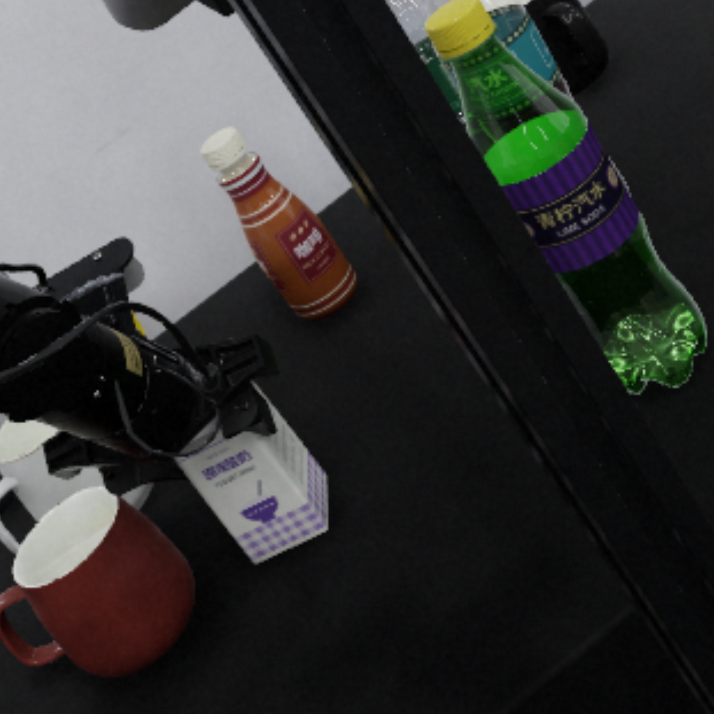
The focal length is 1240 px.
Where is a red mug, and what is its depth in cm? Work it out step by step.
Pixel: (95, 552)
Edges: (28, 535), (154, 660)
Apparent size = √((154 − 28)² + (660 − 535)²) = 177 px
True size ≈ 11.1 cm
Depth = focal length × true size / apparent size = 1240 × 11.1 / 177 = 77.8 cm
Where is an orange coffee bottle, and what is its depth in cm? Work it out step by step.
Pixel: (292, 260)
Edges: (217, 133), (336, 311)
Apparent size = √((336 − 217)² + (311 − 133)²) = 214 px
True size ≈ 16.7 cm
Depth = focal length × true size / apparent size = 1240 × 16.7 / 214 = 96.8 cm
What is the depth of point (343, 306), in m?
0.963
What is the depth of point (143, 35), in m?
1.066
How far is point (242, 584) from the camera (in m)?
0.761
